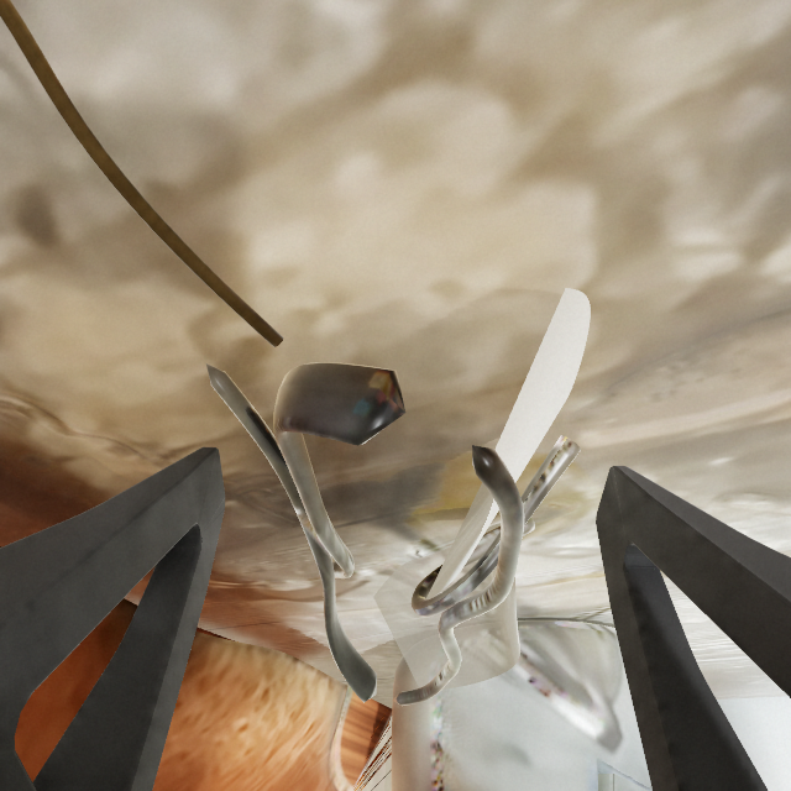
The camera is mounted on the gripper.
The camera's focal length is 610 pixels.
lateral correction for the spot at pixel (229,686) ... left
lateral correction for the spot at pixel (214,376) ... left
lateral correction for the spot at pixel (490,724) ... right
tool tip to the spot at pixel (490,724) along axis ... 0.061 m
jaw tips to the spot at pixel (229,686) forward along the gripper's pointing direction ... 0.058 m
